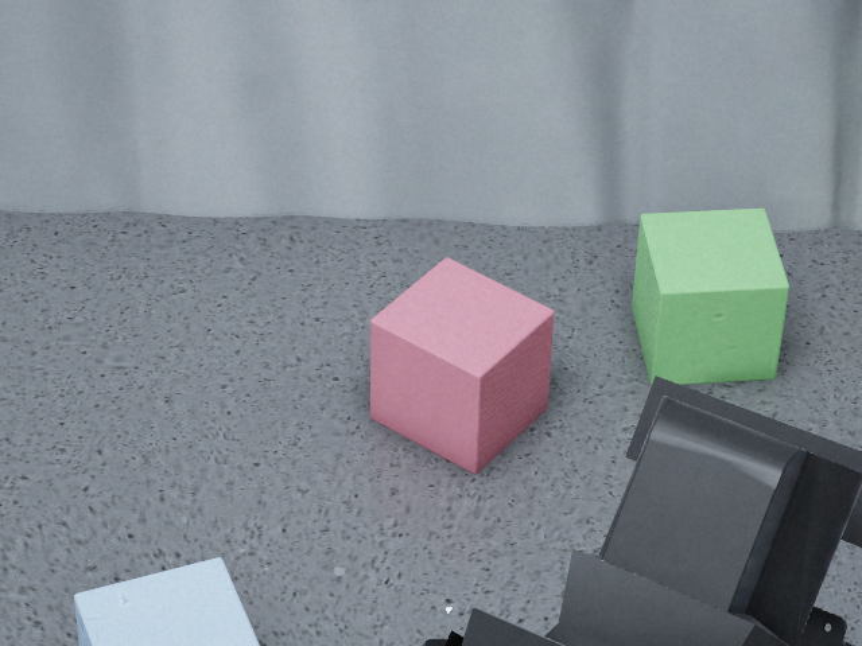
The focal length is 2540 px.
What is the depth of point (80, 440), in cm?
104.7
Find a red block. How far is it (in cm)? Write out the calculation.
Pixel: (496, 357)
Endpoints: (418, 444), (499, 283)
Apparent span = sqrt((499 - 418)**2 + (444 - 283)**2) = 180 px
Actual span ~ 7.4 cm
Distance from the camera = focal length * actual span / apparent span = 2540 * 7.4 / 180 = 104.4 cm
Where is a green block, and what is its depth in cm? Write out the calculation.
Pixel: (684, 268)
Endpoints: (706, 211), (714, 381)
Apparent span = sqrt((714 - 706)**2 + (381 - 211)**2) = 170 px
Actual span ~ 7.3 cm
Distance from the camera = focal length * actual span / apparent span = 2540 * 7.3 / 170 = 109.1 cm
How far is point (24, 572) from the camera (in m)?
0.991
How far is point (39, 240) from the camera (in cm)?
114.5
